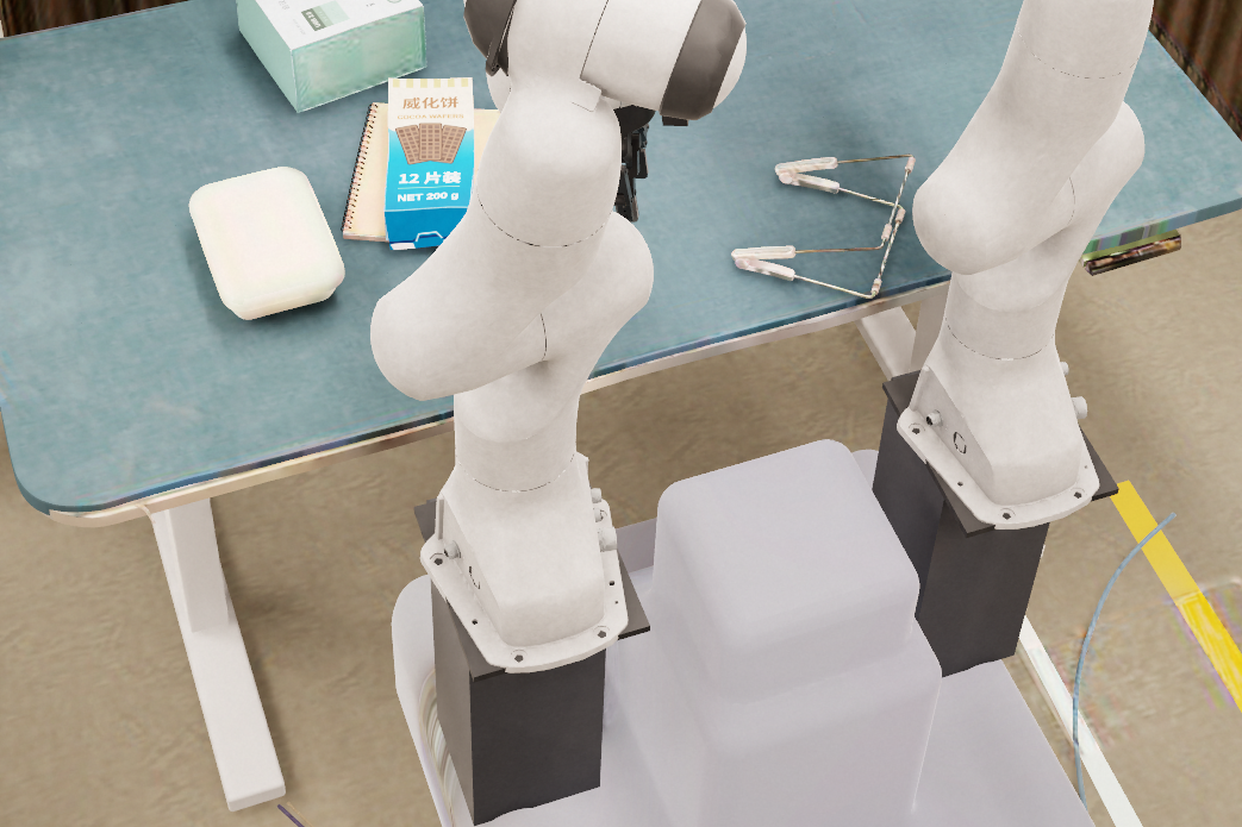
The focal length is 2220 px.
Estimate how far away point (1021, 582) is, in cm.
242.9
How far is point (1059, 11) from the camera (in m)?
1.853
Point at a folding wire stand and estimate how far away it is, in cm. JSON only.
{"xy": [750, 261], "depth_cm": 241.0}
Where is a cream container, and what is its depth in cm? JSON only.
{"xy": [276, 215], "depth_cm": 234.5}
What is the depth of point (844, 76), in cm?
265.4
